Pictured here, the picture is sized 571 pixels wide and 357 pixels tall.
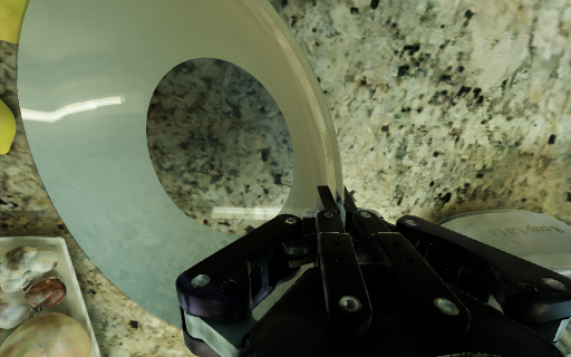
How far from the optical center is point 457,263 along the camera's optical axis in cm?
10.4

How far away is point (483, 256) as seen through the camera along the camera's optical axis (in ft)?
0.318

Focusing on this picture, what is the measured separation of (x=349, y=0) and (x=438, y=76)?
0.126 m

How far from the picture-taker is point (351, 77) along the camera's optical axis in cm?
28.8

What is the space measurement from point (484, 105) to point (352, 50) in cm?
16.7

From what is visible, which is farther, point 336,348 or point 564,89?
point 564,89

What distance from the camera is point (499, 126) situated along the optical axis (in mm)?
315

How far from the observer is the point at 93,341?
36.4 cm

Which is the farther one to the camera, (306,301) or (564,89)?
(564,89)

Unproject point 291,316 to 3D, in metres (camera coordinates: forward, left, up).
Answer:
(0.074, -0.002, -0.038)

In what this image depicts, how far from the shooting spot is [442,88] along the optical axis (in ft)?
0.973

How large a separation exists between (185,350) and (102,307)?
14.0cm

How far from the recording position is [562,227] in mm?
296

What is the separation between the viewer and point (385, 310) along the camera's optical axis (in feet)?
0.250

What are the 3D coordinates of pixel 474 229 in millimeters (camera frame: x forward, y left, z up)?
(297, -210, -56)

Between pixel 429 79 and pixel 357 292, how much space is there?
0.294 m

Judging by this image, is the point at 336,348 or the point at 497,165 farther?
the point at 497,165
